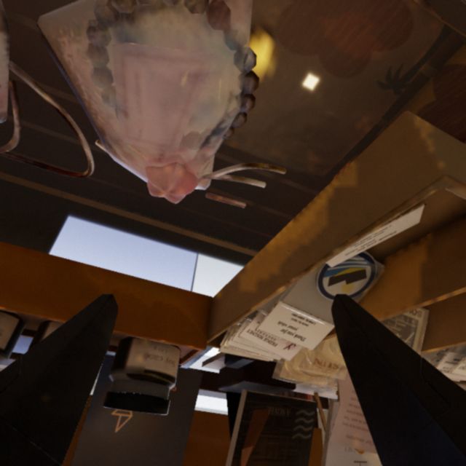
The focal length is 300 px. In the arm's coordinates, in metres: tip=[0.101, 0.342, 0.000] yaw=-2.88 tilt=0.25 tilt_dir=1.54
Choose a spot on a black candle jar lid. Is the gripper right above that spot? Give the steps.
Black candle jar lid: pixel (138, 404)
Going straight down, the gripper lands at: (238, 157)
Offset right in the picture ≈ -0.074 m
Offset up in the picture ≈ -0.178 m
Picture right, in the arm's axes = (cos(yaw), sin(yaw)) = (cos(-2.88), sin(-2.88)) = (-0.966, -0.259)
Picture up, in the arm's axes = (-sin(yaw), cos(yaw)) = (0.259, -0.966)
Move = offset right × picture right + offset up × picture up = -0.074 × (-0.966, -0.259) + (-0.178) × (0.259, -0.966) = (0.025, 0.191) m
New position = tip + move = (0.101, 0.342) + (0.025, 0.191) = (0.126, 0.533) m
Length of the move = √(0.025² + 0.191²) = 0.193 m
Lined up (within 0.02 m)? 0.193 ≥ 0.02, so no
